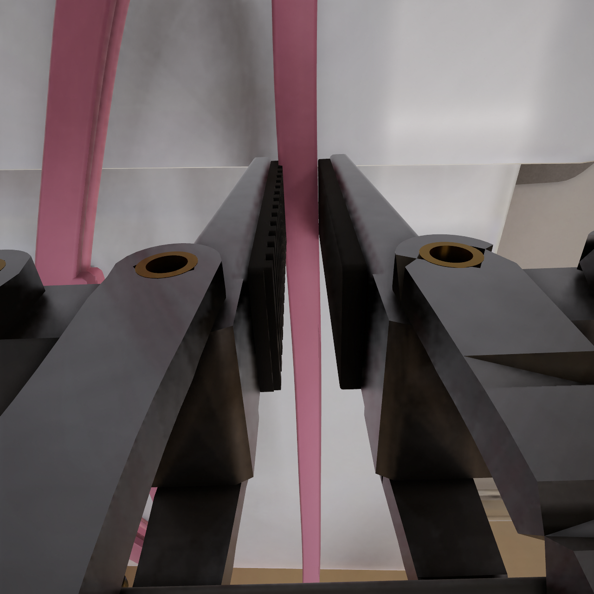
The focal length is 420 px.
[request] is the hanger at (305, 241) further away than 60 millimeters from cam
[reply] Yes
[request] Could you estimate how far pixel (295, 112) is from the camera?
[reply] Its depth is about 9.3 centimeters.
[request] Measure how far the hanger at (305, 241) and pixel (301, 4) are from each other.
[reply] I get 5.1 centimeters.
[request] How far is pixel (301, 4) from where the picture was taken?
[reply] I'd say 8.2 centimeters.
